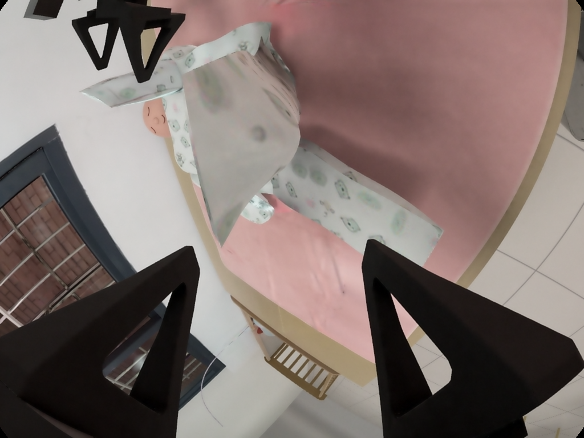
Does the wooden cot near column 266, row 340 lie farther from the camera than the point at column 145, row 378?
Yes
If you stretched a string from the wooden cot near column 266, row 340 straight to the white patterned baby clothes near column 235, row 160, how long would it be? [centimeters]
195.8
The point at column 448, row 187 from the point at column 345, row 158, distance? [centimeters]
13.0
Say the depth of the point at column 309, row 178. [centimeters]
26.4
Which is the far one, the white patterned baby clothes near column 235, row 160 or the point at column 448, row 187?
point at column 448, row 187
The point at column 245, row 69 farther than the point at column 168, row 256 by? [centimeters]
3.9
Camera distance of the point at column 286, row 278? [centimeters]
61.1
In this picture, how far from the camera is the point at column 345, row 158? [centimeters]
29.7
